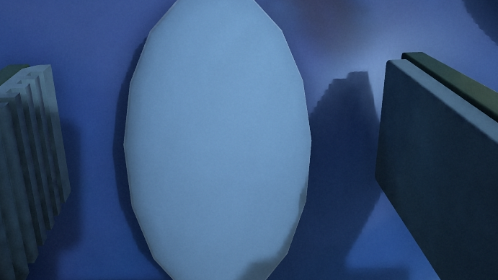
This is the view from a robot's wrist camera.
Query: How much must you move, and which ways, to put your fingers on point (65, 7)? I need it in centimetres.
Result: 2.9 centimeters left, 1.8 centimeters up and 1.6 centimeters forward.
